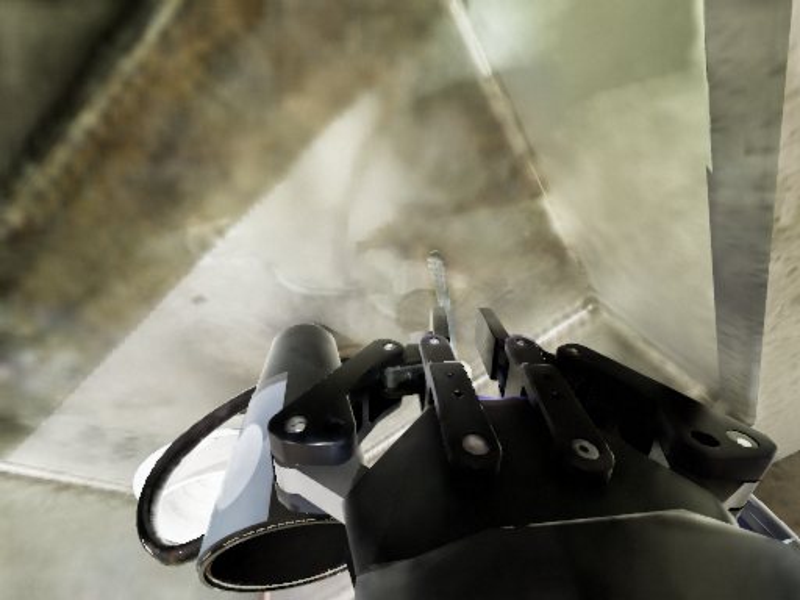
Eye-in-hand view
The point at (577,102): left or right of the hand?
Right.

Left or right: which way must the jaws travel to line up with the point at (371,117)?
Left.

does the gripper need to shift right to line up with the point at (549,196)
Yes.

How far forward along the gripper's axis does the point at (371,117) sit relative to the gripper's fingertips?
6.7 cm.

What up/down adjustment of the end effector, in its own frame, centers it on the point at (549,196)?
Up by 6.0 cm.

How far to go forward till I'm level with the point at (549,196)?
10.8 cm.

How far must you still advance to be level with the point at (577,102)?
1.3 cm.

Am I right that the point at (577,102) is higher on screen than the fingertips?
Yes.

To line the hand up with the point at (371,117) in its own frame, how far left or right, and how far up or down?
Left by 5.2 cm, up by 10.8 cm.

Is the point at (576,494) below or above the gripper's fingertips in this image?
Below.

